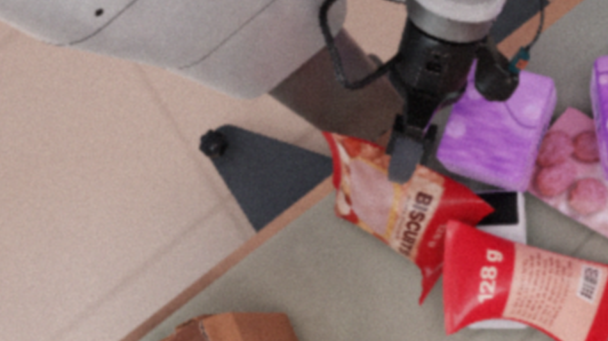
[request] Depth reading at the red snack bag at <582, 292>? (in centimeters) Format: JSON
[reply] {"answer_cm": 72.1}
[request] which one closer to camera, pixel <235, 194> or pixel <374, 251>? Format: JSON
[reply] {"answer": "pixel <374, 251>"}
[request] How far is pixel <543, 269> from me, looking through this camera? (in centimeters) Format: JSON
[reply] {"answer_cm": 72.2}
[request] Taking 90 cm as the threshold, is pixel <38, 4> beyond it from the camera? Format: JSON
[reply] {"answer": false}
